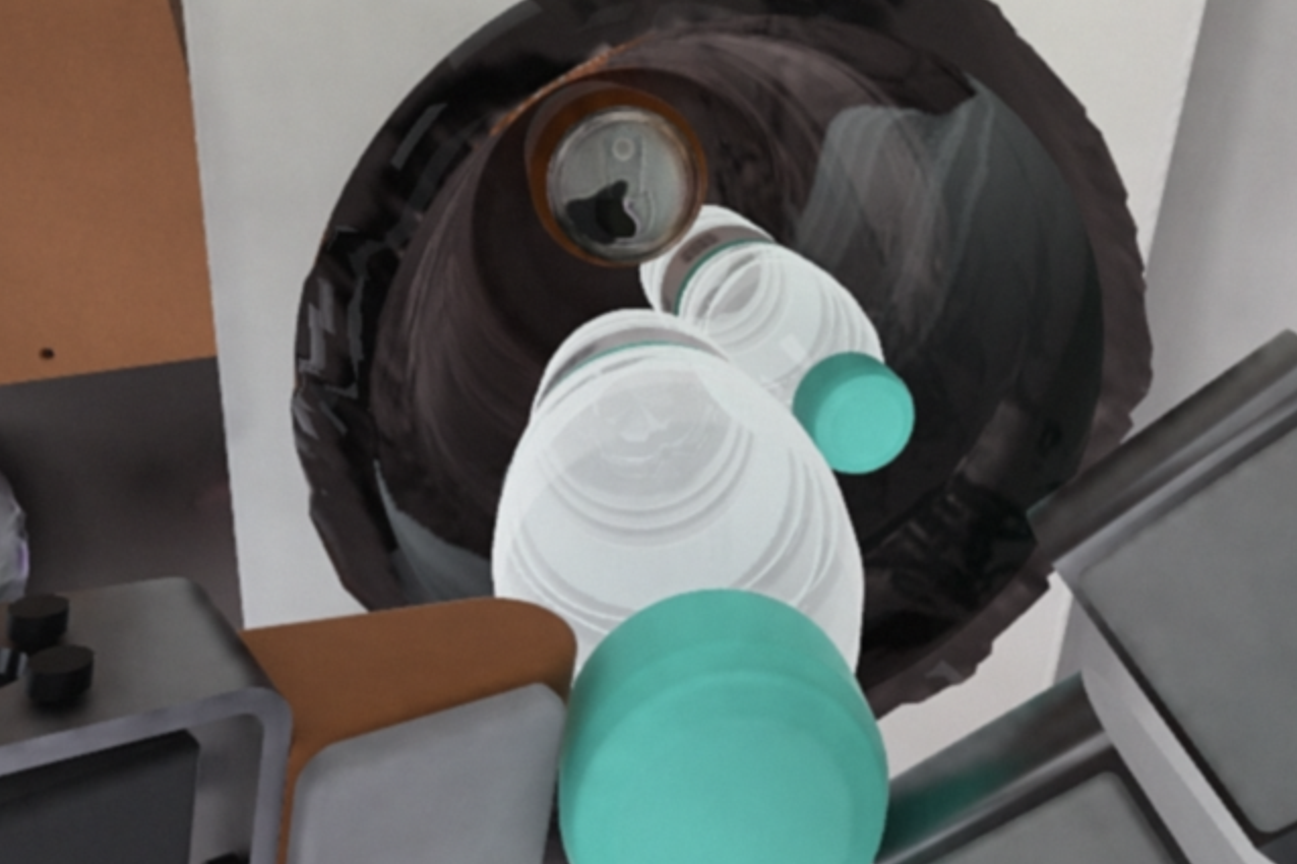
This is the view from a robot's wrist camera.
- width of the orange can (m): 0.065
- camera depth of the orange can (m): 0.318
